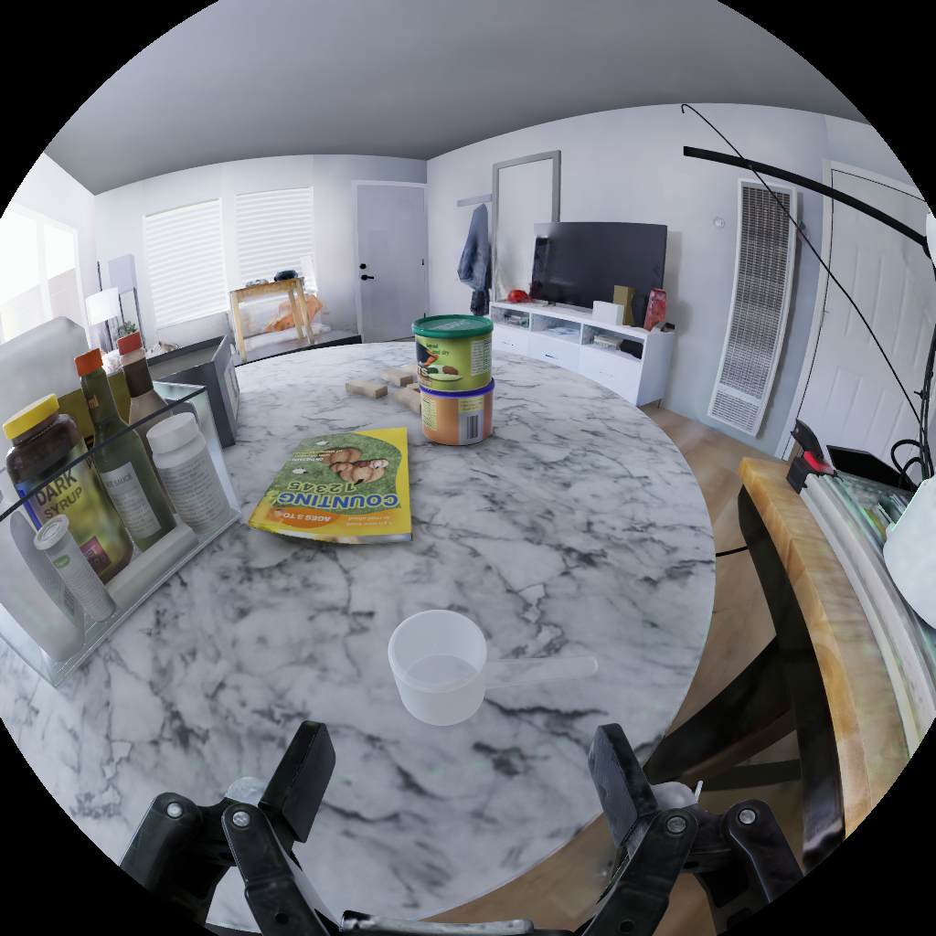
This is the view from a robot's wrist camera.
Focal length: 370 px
- Which way is the clear organizer tray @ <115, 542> from the gripper, left or right?
= left
- Which way is the green lid @ <443, 323> from the gripper, left or right?
= left
- Which way is the book @ <310, 493> from the gripper, left or right?
= left
- Which way is the spot at <312, 616> from the gripper, left or right?
= left
- Which way is the spot at <367, 798> from the gripper, left or right?
= left
- What's the camera's distance to the clear organizer tray (inches)? Round it.
= 7
- my fingertips and the white scooper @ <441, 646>: how far apart (inches)? Round it.
= 2
- How far is the book @ <310, 493> in front of your fingers, counting only the gripper's forward direction (inches)? Round it.
= 8
